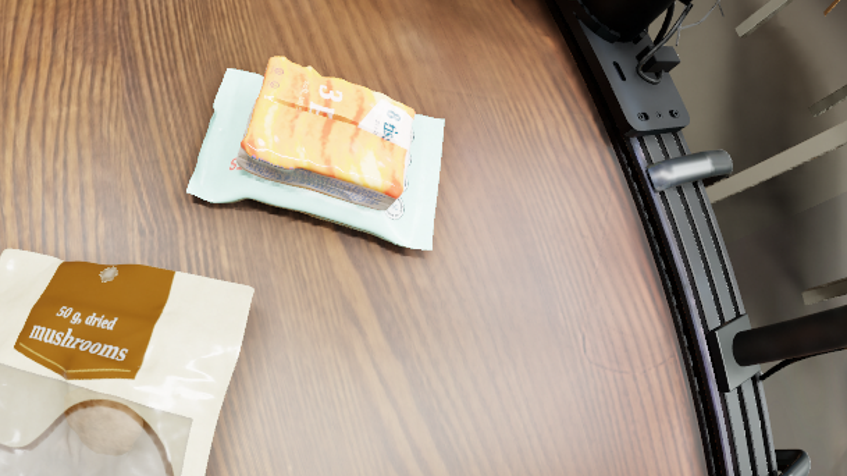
I'd like to know the width of the orange tissue pack at (316, 110). Reply in plain English. Answer: The real width of the orange tissue pack at (316, 110) is roughly 3.0 inches.
Range to the orange tissue pack at (316, 110)? Reply in plain English. Answer: The camera depth at the orange tissue pack at (316, 110) is 8.9 inches.
